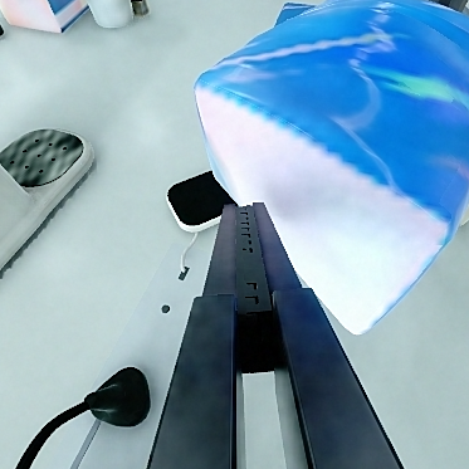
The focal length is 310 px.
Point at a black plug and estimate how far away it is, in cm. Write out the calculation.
Pixel: (116, 408)
Edge pixels: (107, 379), (140, 423)
Span in the image = √((140 − 107)² + (423 − 379)²) = 55 px
Physical span ≈ 3.7 cm
Depth = focal length × physical span ÷ span in the image = 310 × 3.7 ÷ 55 = 20.9 cm
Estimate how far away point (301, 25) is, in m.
0.104
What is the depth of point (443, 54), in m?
0.092
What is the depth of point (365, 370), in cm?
23.5
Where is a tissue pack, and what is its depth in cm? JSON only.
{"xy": [374, 127], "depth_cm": 8.0}
